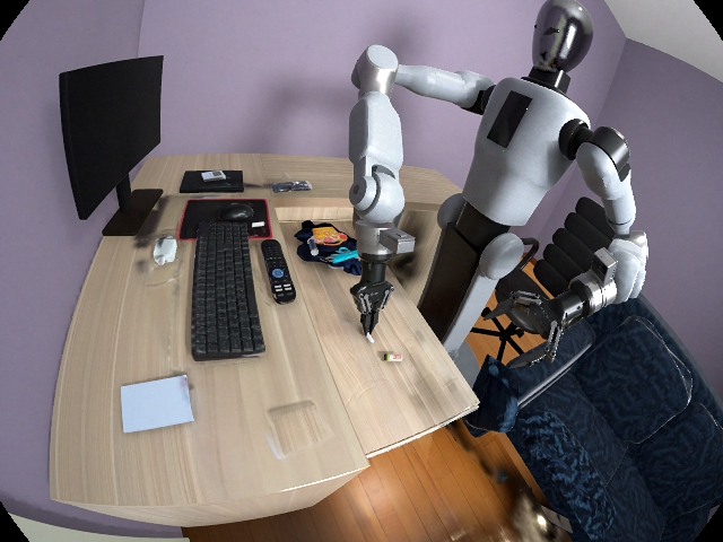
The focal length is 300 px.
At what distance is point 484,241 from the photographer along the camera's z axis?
0.760 metres

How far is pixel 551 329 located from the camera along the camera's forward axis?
1.302ft

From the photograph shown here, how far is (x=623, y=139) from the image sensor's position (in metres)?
0.394

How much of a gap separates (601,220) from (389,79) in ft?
4.823

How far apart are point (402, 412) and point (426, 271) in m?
0.988

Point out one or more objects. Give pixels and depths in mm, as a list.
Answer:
- black notebook (191,177): 825 mm
- white charger plug (165,243): 554 mm
- navy cloth (303,251): 825 mm
- remote control (269,247): 639 mm
- pale flat rectangle (157,412): 318 mm
- black computer mouse (241,216): 712 mm

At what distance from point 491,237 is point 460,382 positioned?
0.398 meters

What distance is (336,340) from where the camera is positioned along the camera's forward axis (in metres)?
0.624

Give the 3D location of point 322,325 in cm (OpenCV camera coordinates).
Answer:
(-8.7, 12.2, 64.6)

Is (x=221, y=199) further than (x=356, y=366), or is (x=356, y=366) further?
(x=221, y=199)

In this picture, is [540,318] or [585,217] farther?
[585,217]

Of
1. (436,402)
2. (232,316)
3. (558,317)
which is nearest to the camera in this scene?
(558,317)

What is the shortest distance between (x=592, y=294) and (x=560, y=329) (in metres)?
0.089

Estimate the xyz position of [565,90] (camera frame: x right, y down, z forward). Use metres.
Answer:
(0.503, -0.444, 0.509)

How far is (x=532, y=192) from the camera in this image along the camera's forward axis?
64.2 cm

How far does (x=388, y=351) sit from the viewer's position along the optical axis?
0.634 m

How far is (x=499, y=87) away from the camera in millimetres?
595

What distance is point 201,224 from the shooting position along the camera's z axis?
64.7 cm
